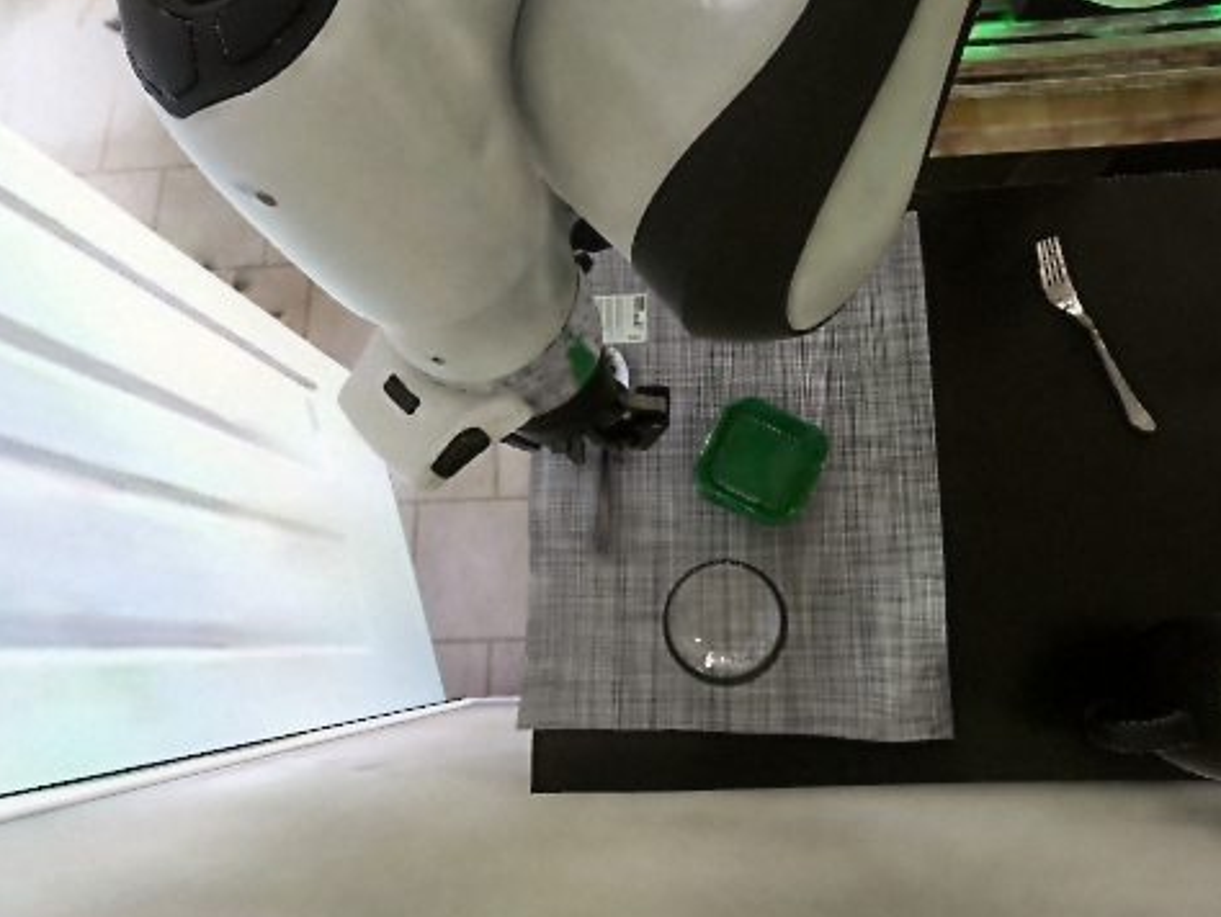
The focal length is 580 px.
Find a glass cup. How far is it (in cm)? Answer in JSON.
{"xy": [732, 609], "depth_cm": 45.1}
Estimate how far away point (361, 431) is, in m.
0.271
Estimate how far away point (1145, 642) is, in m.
0.389
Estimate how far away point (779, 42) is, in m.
0.136
